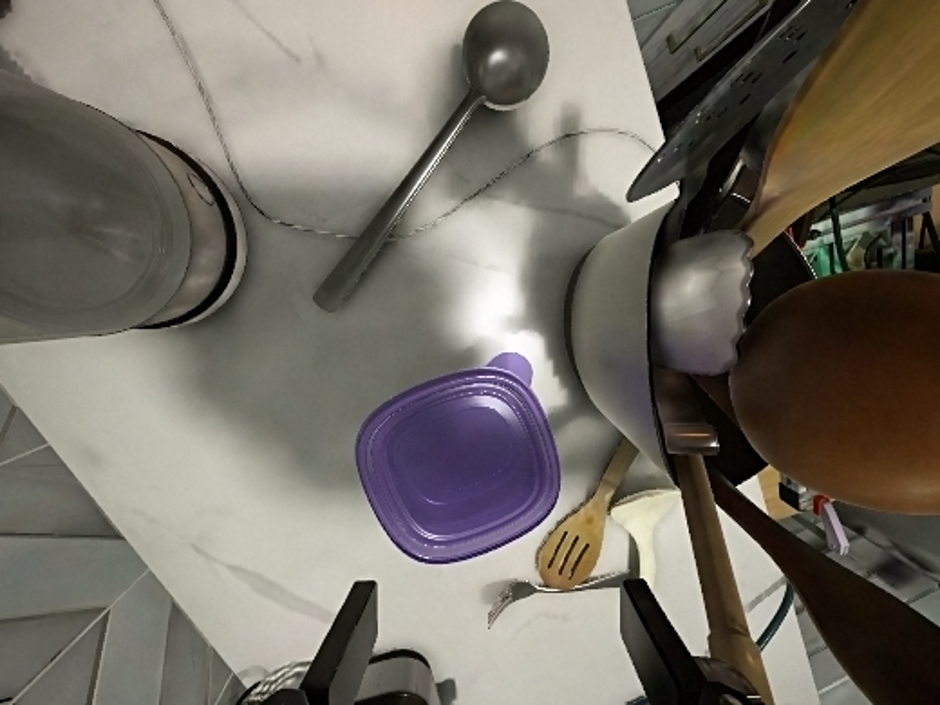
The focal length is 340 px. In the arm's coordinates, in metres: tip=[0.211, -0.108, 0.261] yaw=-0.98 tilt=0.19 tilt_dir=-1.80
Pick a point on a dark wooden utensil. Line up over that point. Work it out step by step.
Dark wooden utensil: pixel (863, 639)
Spot straight below the gripper: (467, 413)
Error right in the image: about 0.187 m
Error up in the image: about -0.065 m
Image right, in the arm's axes = (cos(yaw), sin(yaw)) = (cos(-0.98), sin(-0.98)) = (0.557, -0.830)
Image up, in the arm's axes = (-sin(yaw), cos(yaw)) = (0.830, 0.557)
Move = error right * image right + error up * image up = 0.187 * (0.557, -0.830) + (-0.065) * (0.830, 0.557) = (0.050, -0.191) m
New position = tip + move = (0.211, -0.108) + (0.050, -0.191) = (0.261, -0.299) m
Distance to move = sqrt(0.050^2 + (-0.191)^2) = 0.197 m
Already lined up (within 0.02 m)? 0.197 >= 0.02, so no
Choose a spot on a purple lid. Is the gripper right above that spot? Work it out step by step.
Purple lid: pixel (469, 467)
Spot straight below the gripper: (467, 413)
Error right in the image: about 0.001 m
Error up in the image: about -0.051 m
Image right, in the arm's axes = (cos(yaw), sin(yaw)) = (cos(-0.98), sin(-0.98)) = (0.557, -0.830)
Image up, in the arm's axes = (-sin(yaw), cos(yaw)) = (0.830, 0.557)
Move = error right * image right + error up * image up = 0.001 * (0.557, -0.830) + (-0.051) * (0.830, 0.557) = (-0.042, -0.029) m
New position = tip + move = (0.211, -0.108) + (-0.042, -0.029) = (0.169, -0.137) m
Distance to move = sqrt((-0.042)^2 + (-0.029)^2) = 0.051 m
Lined up (within 0.02 m)? 0.051 >= 0.02, so no
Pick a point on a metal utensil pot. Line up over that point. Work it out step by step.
Metal utensil pot: pixel (601, 290)
Spot straight below the gripper: (467, 413)
Error right in the image: about 0.097 m
Error up in the image: about 0.106 m
Image right, in the arm's axes = (cos(yaw), sin(yaw)) = (cos(-0.98), sin(-0.98)) = (0.557, -0.830)
Image up, in the arm's axes = (-sin(yaw), cos(yaw)) = (0.830, 0.557)
Move = error right * image right + error up * image up = 0.097 * (0.557, -0.830) + 0.106 * (0.830, 0.557) = (0.142, -0.021) m
New position = tip + move = (0.211, -0.108) + (0.142, -0.021) = (0.353, -0.129) m
Distance to move = sqrt(0.142^2 + (-0.021)^2) = 0.144 m
Already lined up (within 0.02 m)? 0.144 >= 0.02, so no
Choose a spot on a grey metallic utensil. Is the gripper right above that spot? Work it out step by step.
Grey metallic utensil: pixel (517, 56)
Spot straight below the gripper: (467, 413)
Error right in the image: about 0.049 m
Error up in the image: about 0.302 m
Image right, in the arm's axes = (cos(yaw), sin(yaw)) = (cos(-0.98), sin(-0.98)) = (0.557, -0.830)
Image up, in the arm's axes = (-sin(yaw), cos(yaw)) = (0.830, 0.557)
Move = error right * image right + error up * image up = 0.049 * (0.557, -0.830) + 0.302 * (0.830, 0.557) = (0.278, 0.128) m
New position = tip + move = (0.211, -0.108) + (0.278, 0.128) = (0.489, 0.020) m
Distance to move = sqrt(0.278^2 + 0.128^2) = 0.306 m
Lined up (within 0.02 m)? 0.306 >= 0.02, so no
